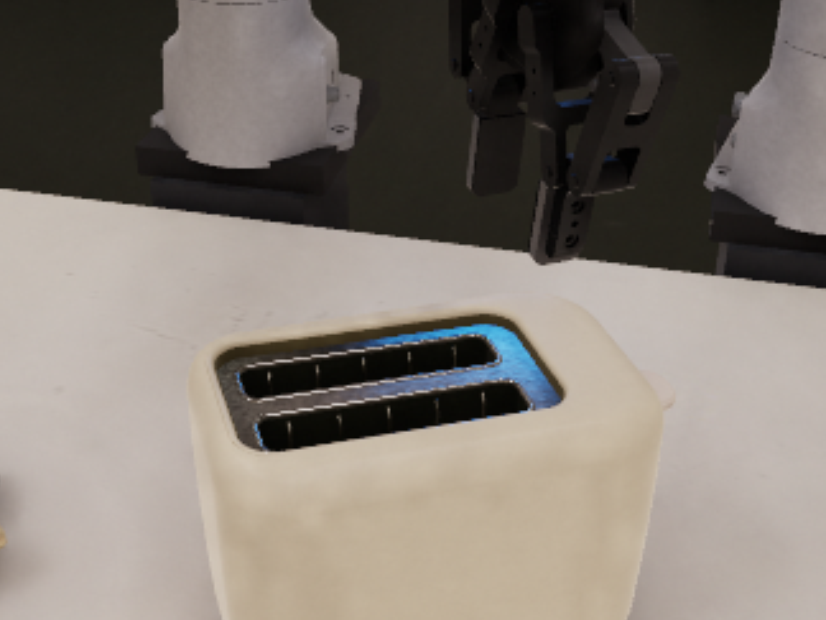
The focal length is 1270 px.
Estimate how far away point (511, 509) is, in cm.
58.9
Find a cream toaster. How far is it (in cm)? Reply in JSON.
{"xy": [396, 460], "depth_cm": 56.0}
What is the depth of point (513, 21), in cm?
49.1
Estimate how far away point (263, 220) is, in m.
1.114
